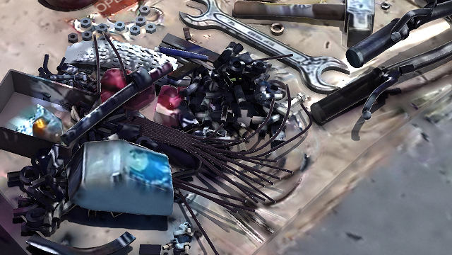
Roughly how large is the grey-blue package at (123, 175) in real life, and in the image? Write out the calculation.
True size: about 15.4 cm
Edges: (66, 170), (172, 180)
Size in the image = sqrt((172 - 66)^2 + (180 - 170)^2) = 106 px
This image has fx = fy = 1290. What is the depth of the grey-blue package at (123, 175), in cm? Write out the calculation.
Depth = focal length * true size / size in the image = 1290 * 15.4 / 106 = 187.4 cm
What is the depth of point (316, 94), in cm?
202.4
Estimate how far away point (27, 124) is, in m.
1.977
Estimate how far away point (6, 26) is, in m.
2.121
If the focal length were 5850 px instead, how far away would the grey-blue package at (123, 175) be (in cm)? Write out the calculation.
Depth = focal length * true size / size in the image = 5850 * 15.4 / 106 = 849.9 cm
